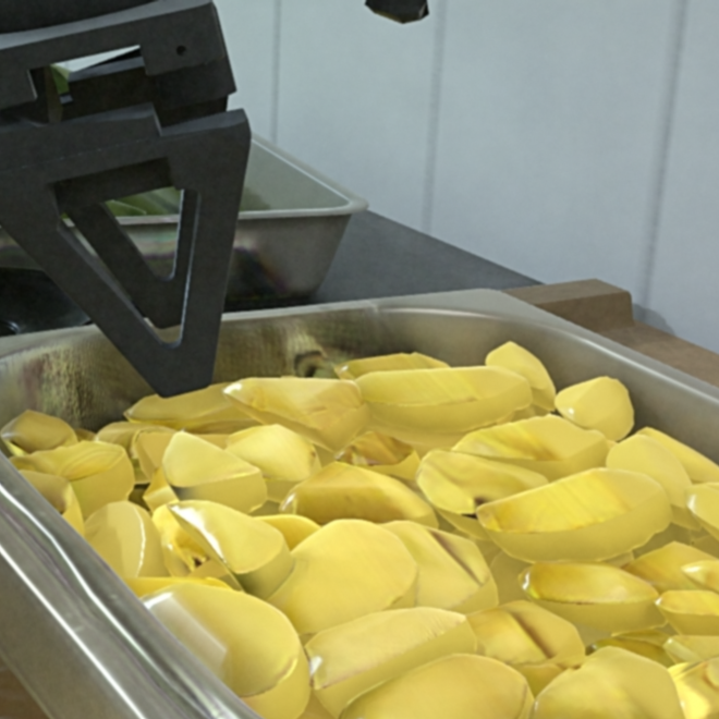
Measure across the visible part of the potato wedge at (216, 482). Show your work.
Real size ~ 3.3 cm
Edges: (163, 456), (261, 505)
Apparent size = sqrt((261 - 163)**2 + (505 - 456)**2) = 110 px
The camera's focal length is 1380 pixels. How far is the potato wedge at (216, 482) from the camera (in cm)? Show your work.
Distance from the camera = focal length * real size / apparent size = 1380 * 3.3 / 110 = 41.4 cm
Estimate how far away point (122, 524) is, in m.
0.41
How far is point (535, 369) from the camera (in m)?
0.54
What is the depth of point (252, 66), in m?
1.30
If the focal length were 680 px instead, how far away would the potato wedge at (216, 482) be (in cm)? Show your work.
Distance from the camera = focal length * real size / apparent size = 680 * 3.3 / 110 = 20.4 cm
